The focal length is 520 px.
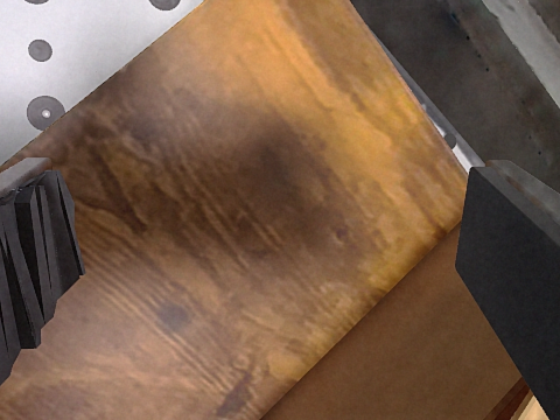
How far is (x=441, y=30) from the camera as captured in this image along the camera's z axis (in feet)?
2.06

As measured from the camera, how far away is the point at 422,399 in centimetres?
17.4

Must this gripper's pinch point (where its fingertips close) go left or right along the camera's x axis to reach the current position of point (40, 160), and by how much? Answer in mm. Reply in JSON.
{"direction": "left", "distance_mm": 36}

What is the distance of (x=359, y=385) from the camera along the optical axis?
0.20 m

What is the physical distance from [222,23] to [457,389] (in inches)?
6.18

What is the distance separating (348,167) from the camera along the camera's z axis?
22.4cm

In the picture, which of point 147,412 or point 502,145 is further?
point 502,145

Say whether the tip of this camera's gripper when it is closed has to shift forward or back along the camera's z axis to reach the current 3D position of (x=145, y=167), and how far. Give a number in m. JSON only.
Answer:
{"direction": "forward", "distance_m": 0.110}

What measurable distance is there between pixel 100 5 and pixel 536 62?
246 mm

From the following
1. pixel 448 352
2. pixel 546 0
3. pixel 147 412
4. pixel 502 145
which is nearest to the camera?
pixel 448 352

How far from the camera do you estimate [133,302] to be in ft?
0.66

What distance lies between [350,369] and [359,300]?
0.110ft

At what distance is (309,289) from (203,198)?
0.200 feet

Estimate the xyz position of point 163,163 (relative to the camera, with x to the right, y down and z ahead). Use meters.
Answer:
(-0.044, -0.018, 0.200)

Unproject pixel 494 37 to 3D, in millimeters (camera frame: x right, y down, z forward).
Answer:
(271, -218, 651)

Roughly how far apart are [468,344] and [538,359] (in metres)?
0.13

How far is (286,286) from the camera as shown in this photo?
0.724 ft

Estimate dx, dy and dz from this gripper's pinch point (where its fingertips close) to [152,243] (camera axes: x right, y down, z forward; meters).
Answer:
(-0.048, 0.012, 0.114)

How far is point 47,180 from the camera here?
0.08 metres

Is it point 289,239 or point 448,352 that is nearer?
point 448,352

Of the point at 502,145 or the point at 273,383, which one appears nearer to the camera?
the point at 273,383

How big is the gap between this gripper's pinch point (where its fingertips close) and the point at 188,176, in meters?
0.12

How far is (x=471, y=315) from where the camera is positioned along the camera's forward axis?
0.627 feet

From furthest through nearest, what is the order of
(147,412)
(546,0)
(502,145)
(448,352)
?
(502,145), (546,0), (147,412), (448,352)

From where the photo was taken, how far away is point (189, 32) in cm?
19.8

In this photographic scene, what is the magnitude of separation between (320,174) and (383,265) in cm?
5.2

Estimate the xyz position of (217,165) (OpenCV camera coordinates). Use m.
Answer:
(-0.025, -0.018, 0.206)
